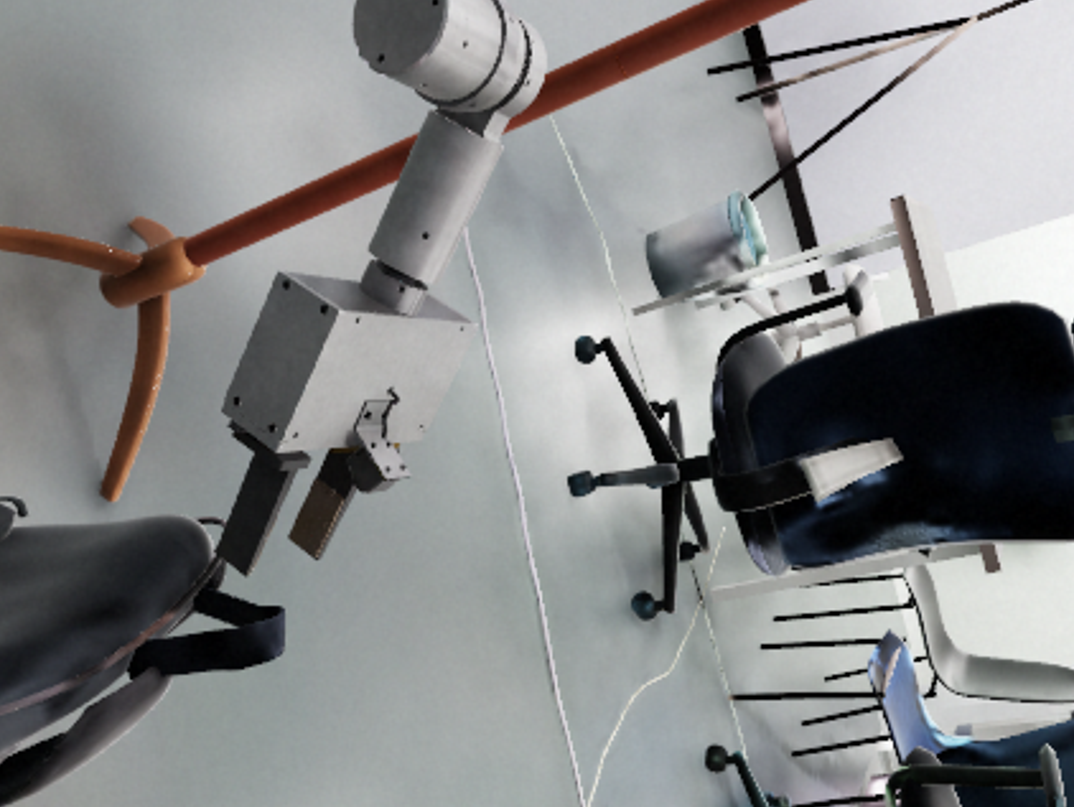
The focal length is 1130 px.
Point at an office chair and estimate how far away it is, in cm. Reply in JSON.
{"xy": [963, 444], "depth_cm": 213.8}
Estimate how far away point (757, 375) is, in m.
2.465
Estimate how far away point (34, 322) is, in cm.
129.8
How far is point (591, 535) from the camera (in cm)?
253.1
